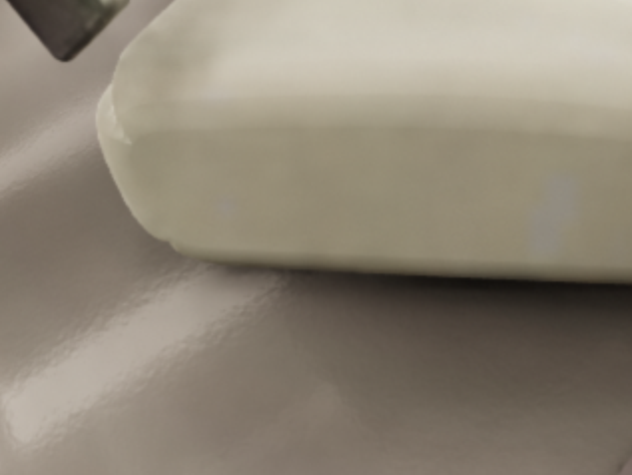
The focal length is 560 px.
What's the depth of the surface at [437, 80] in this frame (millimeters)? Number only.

105

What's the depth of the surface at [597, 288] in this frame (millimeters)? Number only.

144

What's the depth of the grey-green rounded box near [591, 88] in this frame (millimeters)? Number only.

96

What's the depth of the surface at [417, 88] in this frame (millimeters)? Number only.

106

